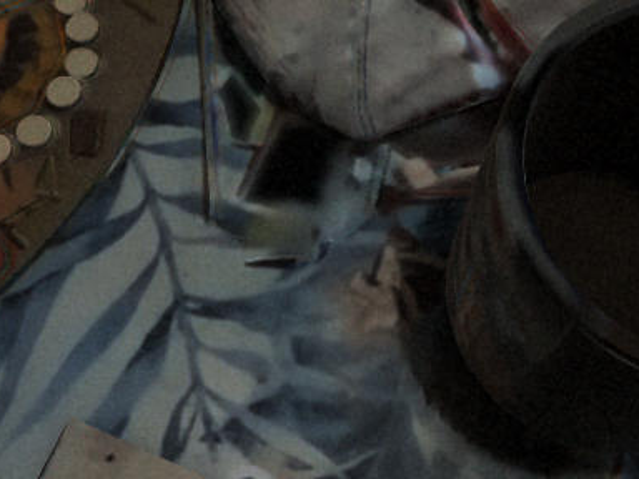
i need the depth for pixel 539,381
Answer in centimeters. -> Looks like 25.9 centimetres.
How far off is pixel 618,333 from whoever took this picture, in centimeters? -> Approximately 20.6 centimetres.
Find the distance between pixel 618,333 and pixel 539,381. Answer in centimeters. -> Roughly 5.7 centimetres.
